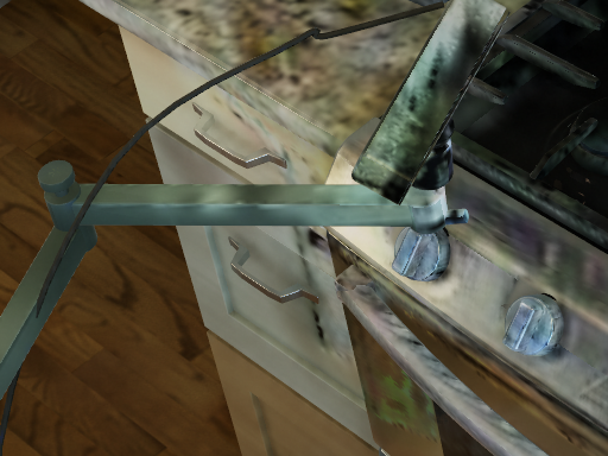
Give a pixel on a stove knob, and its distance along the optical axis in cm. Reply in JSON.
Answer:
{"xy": [545, 324], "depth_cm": 186.0}

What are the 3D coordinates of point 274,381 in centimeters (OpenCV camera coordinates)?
(-3.0, 16.0, 254.2)

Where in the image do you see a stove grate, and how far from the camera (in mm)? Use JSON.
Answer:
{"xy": [511, 177], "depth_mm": 1961}

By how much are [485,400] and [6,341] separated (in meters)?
0.548

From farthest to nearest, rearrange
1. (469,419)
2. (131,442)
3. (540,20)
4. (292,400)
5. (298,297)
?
(131,442) → (292,400) → (298,297) → (540,20) → (469,419)

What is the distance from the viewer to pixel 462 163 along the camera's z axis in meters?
2.007

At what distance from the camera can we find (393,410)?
7.096 ft

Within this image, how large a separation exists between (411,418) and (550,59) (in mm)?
342

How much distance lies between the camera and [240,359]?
2578 mm

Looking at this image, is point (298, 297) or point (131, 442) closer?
point (298, 297)

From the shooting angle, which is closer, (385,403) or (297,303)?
(385,403)

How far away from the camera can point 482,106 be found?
2082mm

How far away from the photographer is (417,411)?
211.9 cm

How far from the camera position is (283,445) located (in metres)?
2.655

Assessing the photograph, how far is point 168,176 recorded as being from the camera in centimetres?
243.7

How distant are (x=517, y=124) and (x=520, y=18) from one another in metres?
0.094

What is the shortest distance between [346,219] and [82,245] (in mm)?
181

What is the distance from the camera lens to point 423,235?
6.338ft

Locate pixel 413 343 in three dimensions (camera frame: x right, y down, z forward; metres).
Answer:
(0.089, 0.093, 1.975)
